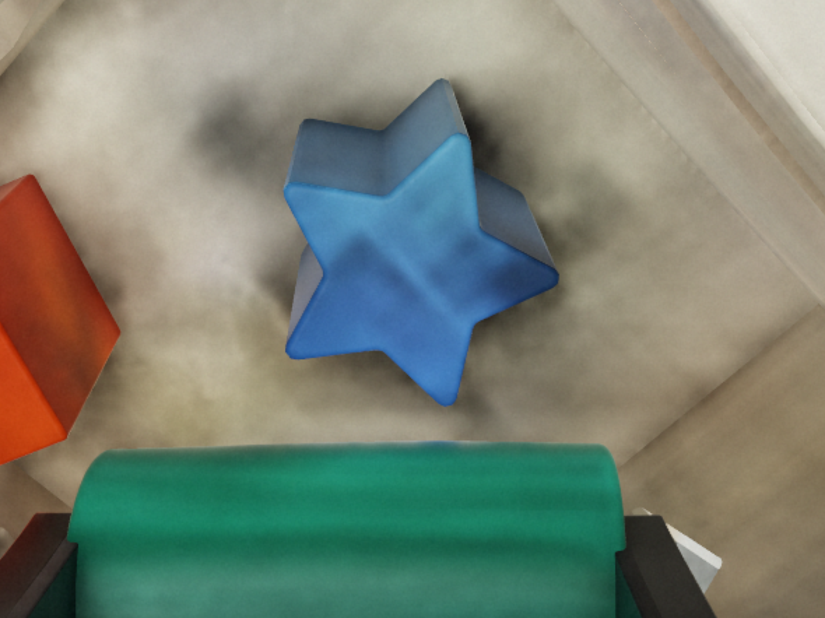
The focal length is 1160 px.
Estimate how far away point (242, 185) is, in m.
0.184
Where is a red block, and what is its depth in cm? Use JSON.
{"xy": [7, 318], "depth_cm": 15.5}
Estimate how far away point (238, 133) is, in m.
0.181
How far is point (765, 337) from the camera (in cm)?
19.7
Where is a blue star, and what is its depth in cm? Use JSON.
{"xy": [406, 288], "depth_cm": 15.0}
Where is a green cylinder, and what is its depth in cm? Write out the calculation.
Location: (427, 547)
Edges: (77, 573), (615, 575)
Apparent size = sqrt((615 - 77)^2 + (575 - 573)^2) = 538 px
Actual size: about 5.7 cm
Depth = focal length * actual size / apparent size = 1160 * 5.7 / 538 = 12.3 cm
